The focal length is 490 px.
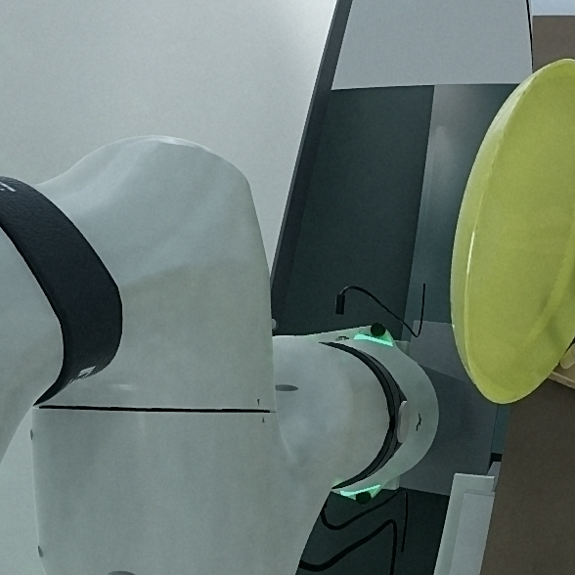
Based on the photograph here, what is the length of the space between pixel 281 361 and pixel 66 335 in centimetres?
19.7

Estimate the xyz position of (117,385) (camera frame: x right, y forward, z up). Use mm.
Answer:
(-57, 159, -34)

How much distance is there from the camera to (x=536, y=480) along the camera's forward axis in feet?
1.100

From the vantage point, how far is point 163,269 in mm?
152

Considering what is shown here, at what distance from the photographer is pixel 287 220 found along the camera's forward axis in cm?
129.6

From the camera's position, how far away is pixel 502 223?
0.211 m

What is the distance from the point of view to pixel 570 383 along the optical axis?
0.326 meters

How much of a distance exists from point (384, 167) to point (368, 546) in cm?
98.6

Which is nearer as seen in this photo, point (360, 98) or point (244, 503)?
point (244, 503)

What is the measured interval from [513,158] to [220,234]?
0.444 feet

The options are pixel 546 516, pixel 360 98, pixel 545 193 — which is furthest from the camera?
pixel 360 98

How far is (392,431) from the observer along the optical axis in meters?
0.355

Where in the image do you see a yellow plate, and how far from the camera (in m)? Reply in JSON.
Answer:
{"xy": [556, 161], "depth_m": 0.233}

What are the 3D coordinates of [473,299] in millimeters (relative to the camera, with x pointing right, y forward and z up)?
(84, 213, -7)

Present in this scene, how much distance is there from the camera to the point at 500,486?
34.7cm

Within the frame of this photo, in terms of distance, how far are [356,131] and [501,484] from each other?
1189mm

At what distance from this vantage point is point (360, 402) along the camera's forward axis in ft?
0.989

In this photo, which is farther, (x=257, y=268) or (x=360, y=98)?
(x=360, y=98)
